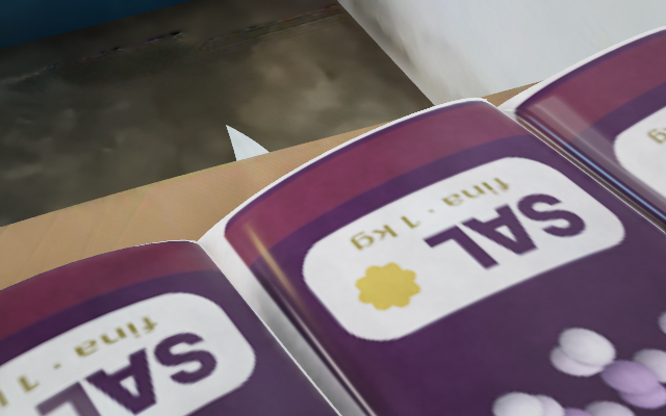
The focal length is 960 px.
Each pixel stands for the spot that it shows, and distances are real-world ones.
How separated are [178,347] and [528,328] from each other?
11.0 centimetres

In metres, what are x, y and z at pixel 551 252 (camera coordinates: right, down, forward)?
(0.073, 0.015, 0.320)

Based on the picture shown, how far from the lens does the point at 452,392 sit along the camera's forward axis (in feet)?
0.938

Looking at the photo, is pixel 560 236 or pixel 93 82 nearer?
pixel 560 236

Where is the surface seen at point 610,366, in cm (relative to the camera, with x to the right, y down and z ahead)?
(8.3, 4.8, 28.7)

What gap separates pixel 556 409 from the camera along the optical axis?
27.8cm

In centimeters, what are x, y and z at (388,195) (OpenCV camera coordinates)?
(2.0, -0.5, 34.0)

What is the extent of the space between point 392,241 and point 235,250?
0.058 m

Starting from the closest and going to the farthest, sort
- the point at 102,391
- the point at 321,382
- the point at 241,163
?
1. the point at 102,391
2. the point at 321,382
3. the point at 241,163

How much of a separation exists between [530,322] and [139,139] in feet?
1.501

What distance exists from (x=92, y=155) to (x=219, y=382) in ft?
1.516

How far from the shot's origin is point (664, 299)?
30.7 centimetres

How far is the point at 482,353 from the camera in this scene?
294 millimetres

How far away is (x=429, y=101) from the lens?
74.7 centimetres

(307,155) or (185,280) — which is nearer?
(185,280)

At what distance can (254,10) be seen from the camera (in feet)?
2.682

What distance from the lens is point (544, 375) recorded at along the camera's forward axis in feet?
0.939

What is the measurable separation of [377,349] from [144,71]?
506 mm

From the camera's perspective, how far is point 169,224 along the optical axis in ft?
1.330

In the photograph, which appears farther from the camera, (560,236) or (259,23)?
(259,23)

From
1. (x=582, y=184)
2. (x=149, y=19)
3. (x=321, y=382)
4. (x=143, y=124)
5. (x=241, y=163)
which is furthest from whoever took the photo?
(x=149, y=19)

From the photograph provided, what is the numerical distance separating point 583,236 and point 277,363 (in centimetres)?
12.0

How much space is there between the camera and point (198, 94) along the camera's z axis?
29.12 inches
